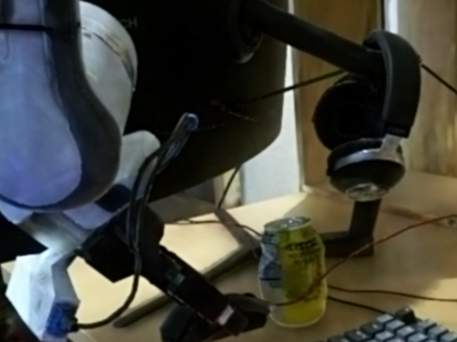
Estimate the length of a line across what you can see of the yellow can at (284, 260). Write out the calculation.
Physical size: about 6.9 cm
Edge pixels: (261, 260), (323, 260)
Size in pixels = 323 - 261 = 62 px
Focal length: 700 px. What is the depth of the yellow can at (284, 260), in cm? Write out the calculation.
Distance from the camera = focal length * physical size / size in pixels = 700 * 6.9 / 62 = 77.9 cm
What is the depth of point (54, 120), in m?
0.42
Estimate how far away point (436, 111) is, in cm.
146.5
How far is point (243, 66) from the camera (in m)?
0.98
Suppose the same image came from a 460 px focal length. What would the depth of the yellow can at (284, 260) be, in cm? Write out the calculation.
Distance from the camera = focal length * physical size / size in pixels = 460 * 6.9 / 62 = 51.2 cm
